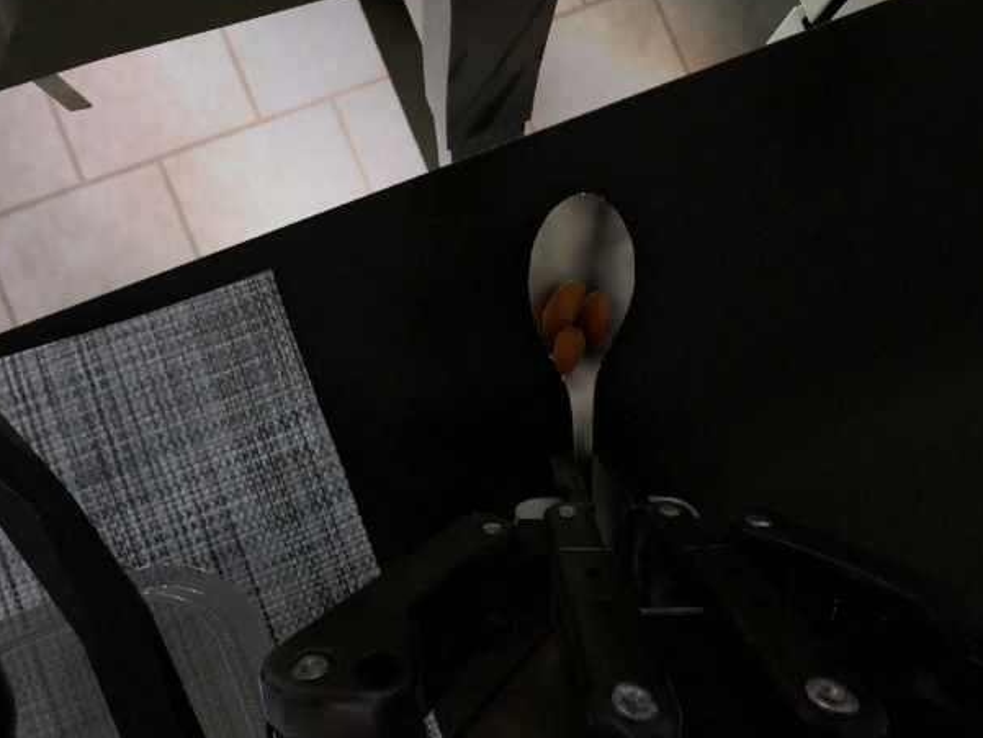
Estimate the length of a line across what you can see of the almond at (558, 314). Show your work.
Physical size ~ 1.9 cm
Edges: (548, 336), (576, 281)
Apparent size = sqrt((576 - 548)**2 + (336 - 281)**2) = 62 px
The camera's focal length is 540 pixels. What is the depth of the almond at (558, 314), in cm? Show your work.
Distance = focal length * physical size / apparent size = 540 * 1.9 / 62 = 16.5 cm
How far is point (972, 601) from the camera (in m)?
0.095
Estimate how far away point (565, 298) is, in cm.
16.7
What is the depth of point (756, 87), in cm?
19.1
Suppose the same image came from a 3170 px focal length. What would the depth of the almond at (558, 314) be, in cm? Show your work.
Distance = focal length * physical size / apparent size = 3170 * 1.9 / 62 = 97.1 cm
